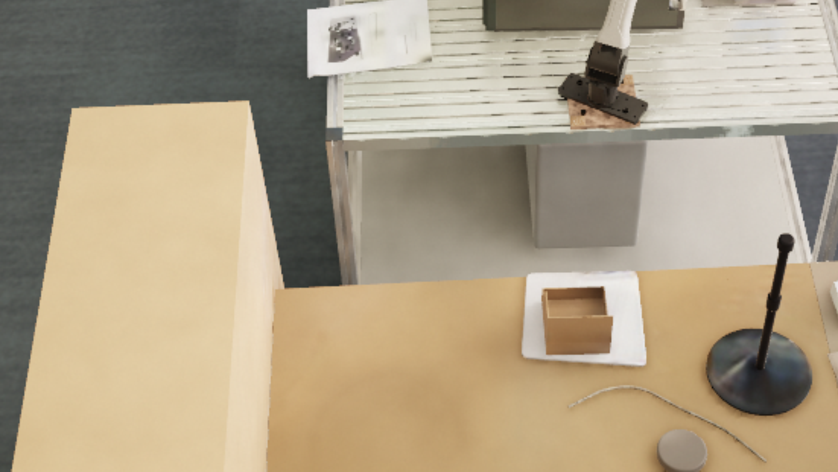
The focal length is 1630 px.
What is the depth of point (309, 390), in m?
3.379
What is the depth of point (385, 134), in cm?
373.4
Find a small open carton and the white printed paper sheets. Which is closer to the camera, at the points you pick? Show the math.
Small open carton: pixel (563, 318), depth ≈ 327.0 cm
White printed paper sheets: pixel (362, 44), depth ≈ 392.9 cm
Comparison: 327.0 < 392.9
Answer: small open carton
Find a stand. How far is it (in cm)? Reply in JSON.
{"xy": [750, 373], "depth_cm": 327.0}
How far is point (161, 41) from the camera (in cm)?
522.5
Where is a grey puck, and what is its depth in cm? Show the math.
Position in the image: (676, 446)
Opposite edges: (657, 450), (706, 450)
Size in the image = 706 − 657 = 49 px
Physical size ≈ 9.4 cm
Distance = focal length × physical size / size in the image = 1630 × 9.4 / 49 = 312.7 cm
